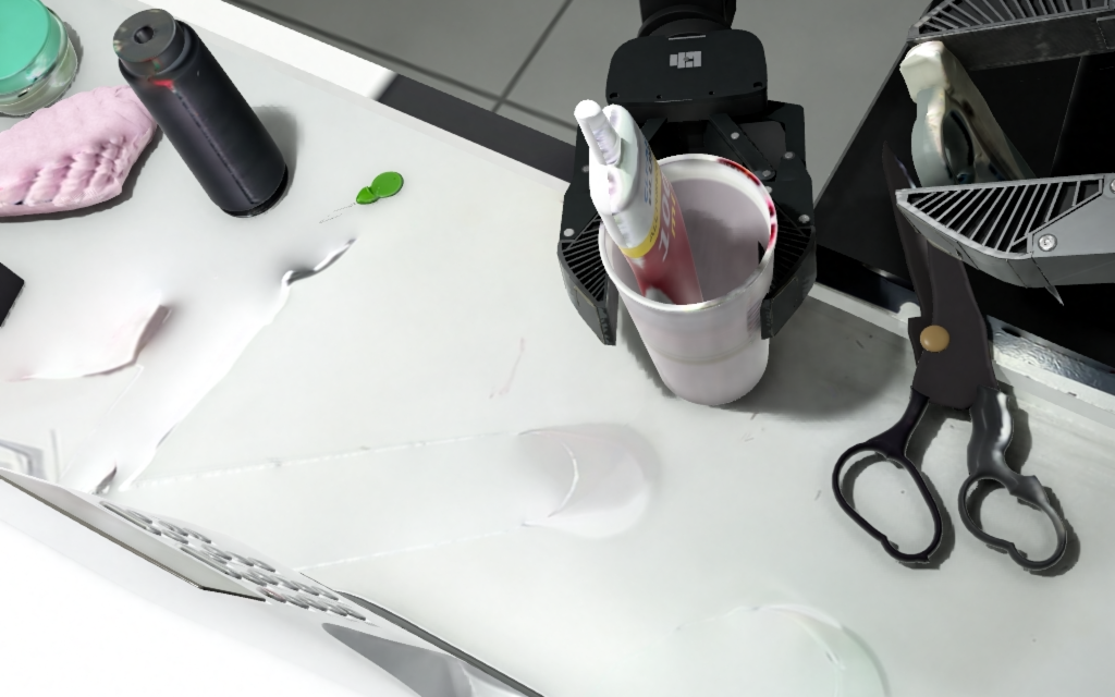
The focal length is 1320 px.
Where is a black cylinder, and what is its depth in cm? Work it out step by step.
Position in the image: (147, 52)
Edges: (166, 136), (236, 86)
Size in the image = sqrt((236 - 166)^2 + (136 - 86)^2) = 86 px
Real size: about 4.3 cm
Depth = focal length * real size / size in the image = 1320 * 4.3 / 86 = 66.0 cm
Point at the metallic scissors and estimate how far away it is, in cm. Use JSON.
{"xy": [947, 93], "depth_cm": 41.4}
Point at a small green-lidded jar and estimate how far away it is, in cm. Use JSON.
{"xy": [31, 95], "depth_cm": 77.3}
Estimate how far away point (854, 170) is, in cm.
128.3
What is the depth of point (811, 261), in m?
0.570
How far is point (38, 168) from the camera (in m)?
0.728
